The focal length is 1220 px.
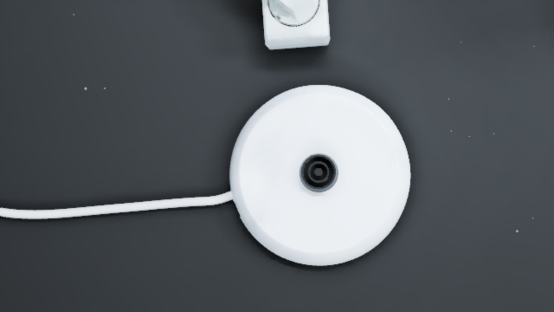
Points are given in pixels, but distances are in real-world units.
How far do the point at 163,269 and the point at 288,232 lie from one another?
105mm

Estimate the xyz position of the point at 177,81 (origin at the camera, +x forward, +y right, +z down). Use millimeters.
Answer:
(954, -78, -59)

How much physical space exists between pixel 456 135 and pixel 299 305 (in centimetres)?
17.7

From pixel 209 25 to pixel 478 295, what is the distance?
294 mm

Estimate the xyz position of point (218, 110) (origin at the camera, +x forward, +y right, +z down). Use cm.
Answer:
(95.0, -4.5, -3.5)

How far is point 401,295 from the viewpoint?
0.930 metres

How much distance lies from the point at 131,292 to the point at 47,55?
197 mm

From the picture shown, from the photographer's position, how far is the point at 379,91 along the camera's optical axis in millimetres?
944

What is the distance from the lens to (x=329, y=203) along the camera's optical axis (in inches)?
36.03

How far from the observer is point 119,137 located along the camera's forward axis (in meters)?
0.953

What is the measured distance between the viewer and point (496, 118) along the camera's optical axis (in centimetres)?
93.6

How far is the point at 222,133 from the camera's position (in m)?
0.948

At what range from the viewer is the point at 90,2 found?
96.3 centimetres

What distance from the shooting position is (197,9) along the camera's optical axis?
958mm

